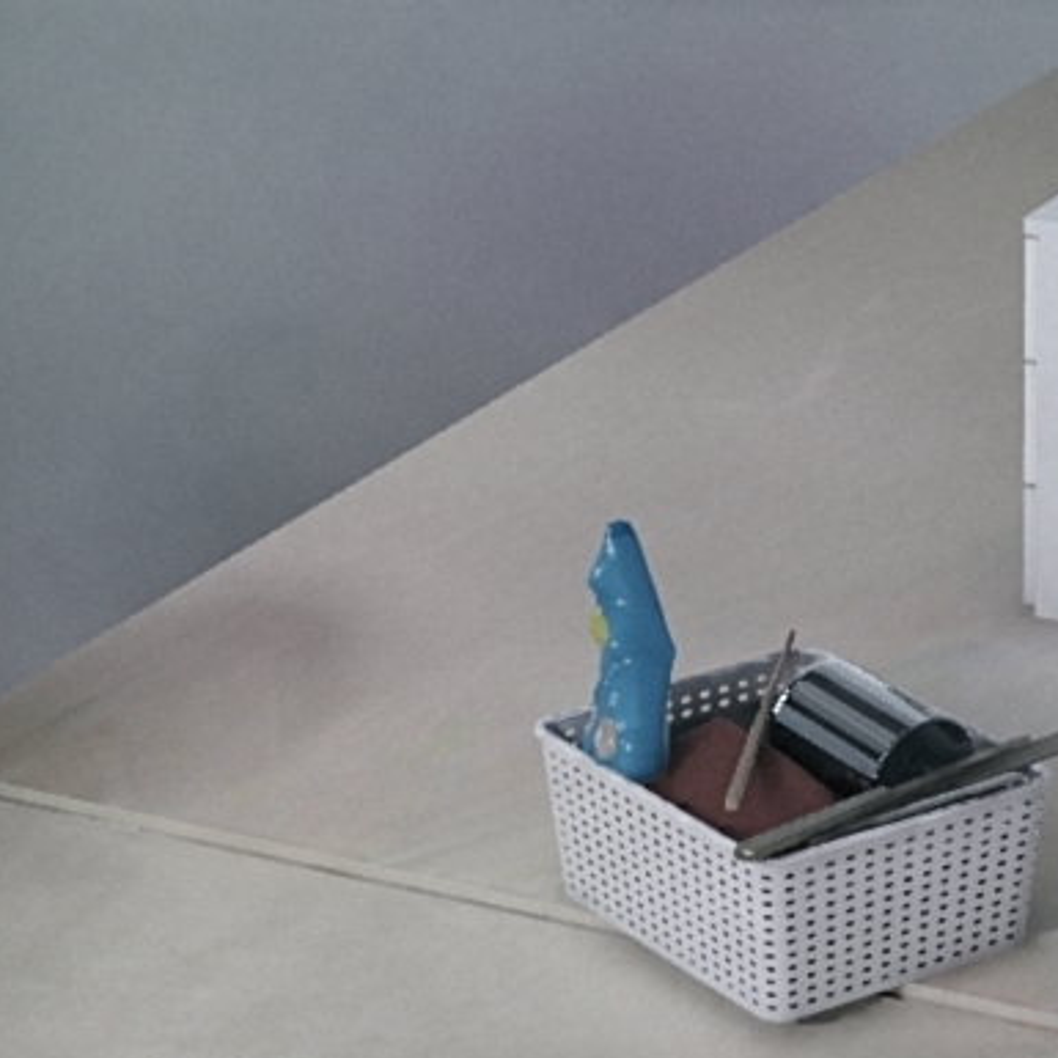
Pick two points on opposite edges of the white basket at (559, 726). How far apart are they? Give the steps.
True size: about 23.5 cm
Edge pixels: (558, 846), (1027, 909)
Apparent size = sqrt((1027 - 558)^2 + (909 - 846)^2) = 473 px
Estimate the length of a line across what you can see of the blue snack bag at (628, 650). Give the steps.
True size: about 12.3 cm
Edge pixels: (622, 774), (635, 533)
Apparent size = sqrt((635 - 622)^2 + (774 - 533)^2) = 241 px
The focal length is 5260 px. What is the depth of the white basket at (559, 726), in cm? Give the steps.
Depth = focal length * true size / apparent size = 5260 * 23.5 / 473 = 261.3 cm
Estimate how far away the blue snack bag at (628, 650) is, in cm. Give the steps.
Depth = focal length * true size / apparent size = 5260 * 12.3 / 241 = 268.5 cm
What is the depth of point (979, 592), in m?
2.965
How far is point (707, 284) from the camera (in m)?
3.477
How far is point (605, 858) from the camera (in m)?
2.560
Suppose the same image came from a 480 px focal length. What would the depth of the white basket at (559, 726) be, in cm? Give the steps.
Depth = focal length * true size / apparent size = 480 * 23.5 / 473 = 23.8 cm
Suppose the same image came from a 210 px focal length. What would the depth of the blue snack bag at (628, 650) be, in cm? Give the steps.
Depth = focal length * true size / apparent size = 210 * 12.3 / 241 = 10.7 cm
